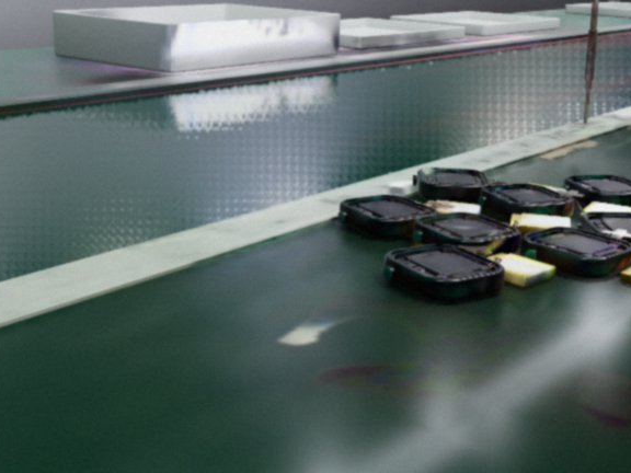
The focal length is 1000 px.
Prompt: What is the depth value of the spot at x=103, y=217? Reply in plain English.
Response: The camera is 20.8 inches from the spot at x=103, y=217.

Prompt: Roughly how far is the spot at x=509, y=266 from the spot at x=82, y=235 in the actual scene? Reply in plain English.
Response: Just about 8.2 inches.

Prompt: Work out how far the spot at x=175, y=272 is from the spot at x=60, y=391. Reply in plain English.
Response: They're about 4.8 inches apart.

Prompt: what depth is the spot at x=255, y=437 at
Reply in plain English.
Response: It's roughly 11.6 inches from the lens.

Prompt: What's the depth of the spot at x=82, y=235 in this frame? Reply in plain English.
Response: Depth: 19.4 inches.

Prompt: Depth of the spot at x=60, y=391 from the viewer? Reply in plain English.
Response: Its depth is about 12.5 inches.

